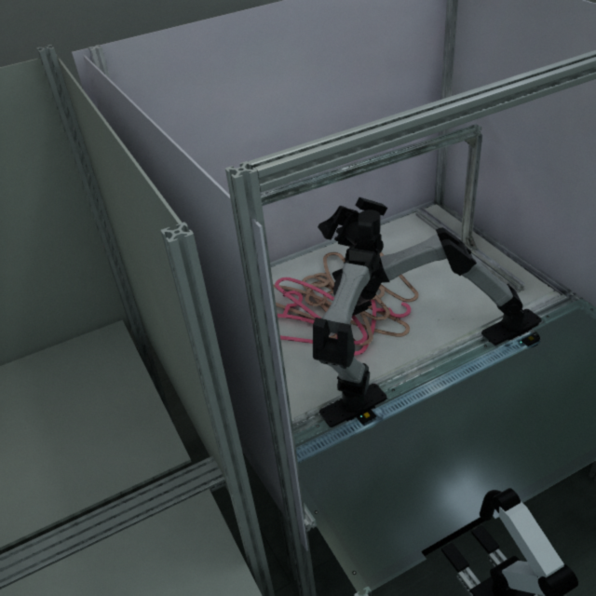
Q1. Compute the norm of the vector from the metal hanging rail seen at (475, 140) to the pink hanger seen at (318, 291).
A1. around 2.4 feet

Q2. Find the distance between the metal hanging rail seen at (475, 140) and the camera.
A2. around 7.1 feet

Q3. Pixel (97, 281) or pixel (458, 220), which one's closer?
A3. pixel (97, 281)

Q4. Tell me the distance from the camera to the pink hanger seen at (318, 291).
A4. around 7.4 feet

Q5. Depth reading at pixel (75, 595)?
A5. around 5.1 feet

